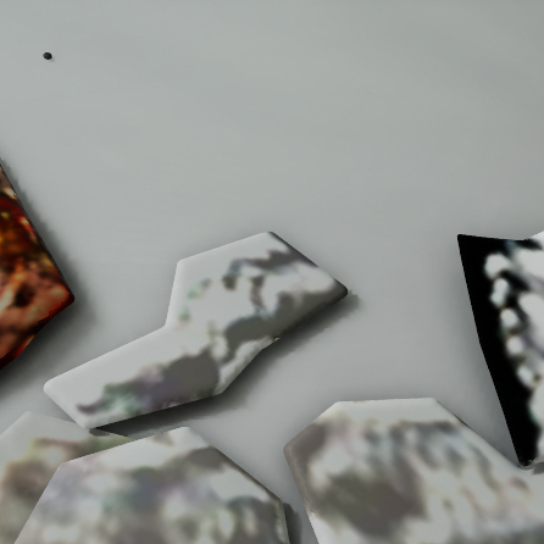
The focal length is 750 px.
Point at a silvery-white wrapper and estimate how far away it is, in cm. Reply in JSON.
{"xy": [187, 366], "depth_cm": 30.9}
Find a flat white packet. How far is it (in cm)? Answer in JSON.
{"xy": [372, 506], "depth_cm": 27.1}
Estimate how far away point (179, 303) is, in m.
0.330
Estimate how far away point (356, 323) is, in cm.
32.9
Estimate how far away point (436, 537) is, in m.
0.264
